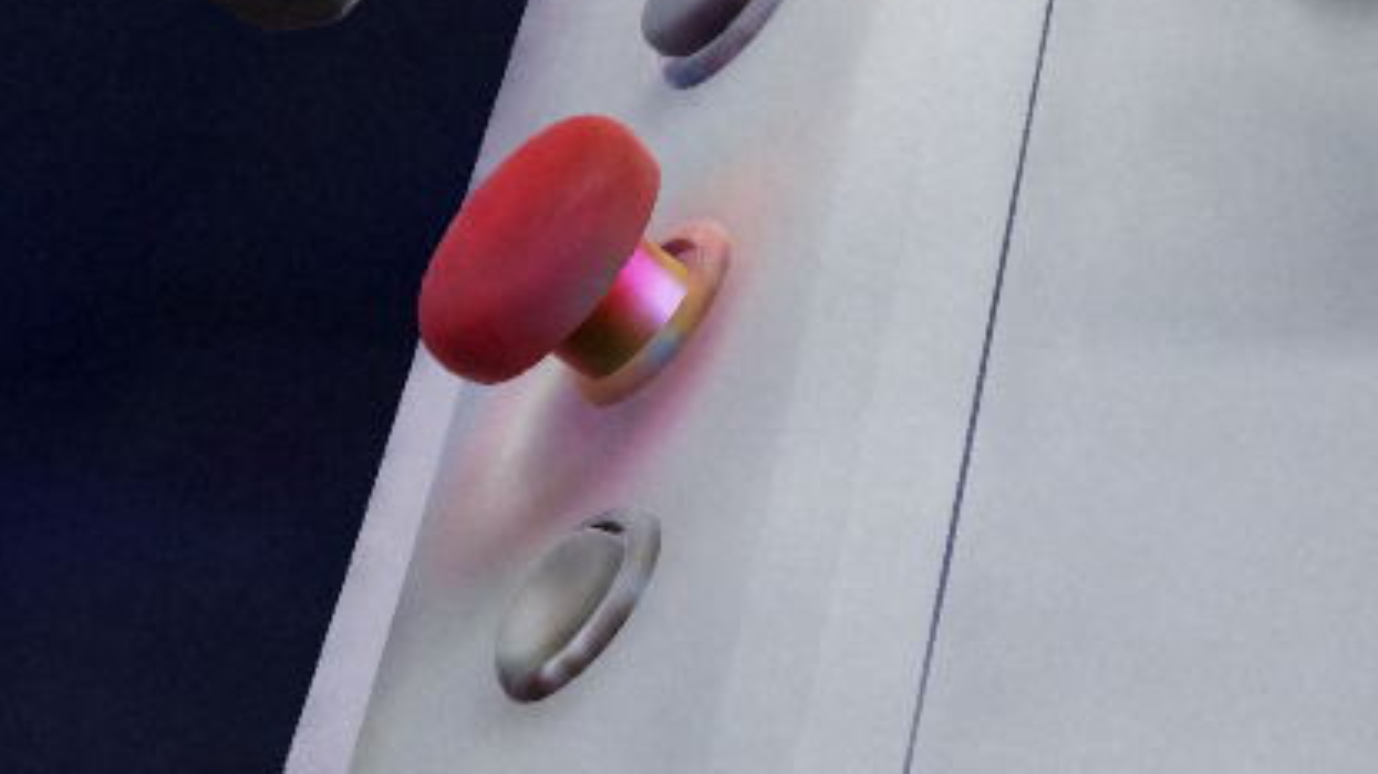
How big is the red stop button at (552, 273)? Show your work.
Real size ≈ 2.7 cm
Edge pixels: (452, 374), (660, 166)
Apparent size = √((660 − 452)² + (374 − 166)²) = 294 px
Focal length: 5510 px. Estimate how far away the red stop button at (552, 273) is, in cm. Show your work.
Depth = focal length × real size ÷ apparent size = 5510 × 2.7 ÷ 294 = 50.6 cm
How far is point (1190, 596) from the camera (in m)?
0.443
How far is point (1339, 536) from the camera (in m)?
0.446
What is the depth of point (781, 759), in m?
0.438
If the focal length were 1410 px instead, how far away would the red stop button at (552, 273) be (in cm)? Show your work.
Depth = focal length × real size ÷ apparent size = 1410 × 2.7 ÷ 294 = 12.9 cm
